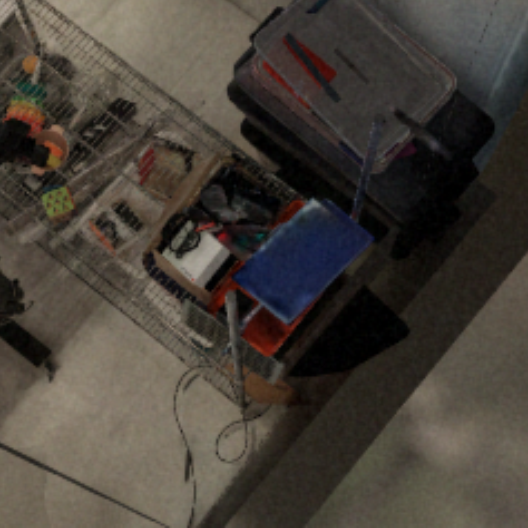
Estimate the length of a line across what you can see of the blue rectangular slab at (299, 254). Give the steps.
Physical size ≈ 18.9 cm
Endpoints: (276, 231), (329, 284)
Apparent size = sqrt((329 - 276)^2 + (284 - 231)^2) = 75 px
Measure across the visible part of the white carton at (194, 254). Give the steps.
Physical size ≈ 12.7 cm
Endpoints: (181, 271), (211, 234)
Apparent size = sqrt((211 - 181)^2 + (271 - 234)^2) = 48 px
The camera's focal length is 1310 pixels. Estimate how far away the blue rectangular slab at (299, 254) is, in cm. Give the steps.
Depth = focal length * physical size / apparent size = 1310 * 18.9 / 75 = 330.1 cm
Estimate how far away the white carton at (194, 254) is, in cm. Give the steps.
Depth = focal length * physical size / apparent size = 1310 * 12.7 / 48 = 346.6 cm
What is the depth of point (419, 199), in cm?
373.2
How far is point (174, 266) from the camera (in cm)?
354.6
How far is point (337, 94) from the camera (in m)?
3.641
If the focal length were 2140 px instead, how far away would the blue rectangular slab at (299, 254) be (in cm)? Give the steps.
Depth = focal length * physical size / apparent size = 2140 * 18.9 / 75 = 539.3 cm
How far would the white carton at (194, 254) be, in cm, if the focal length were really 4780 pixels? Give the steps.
Depth = focal length * physical size / apparent size = 4780 * 12.7 / 48 = 1264.7 cm
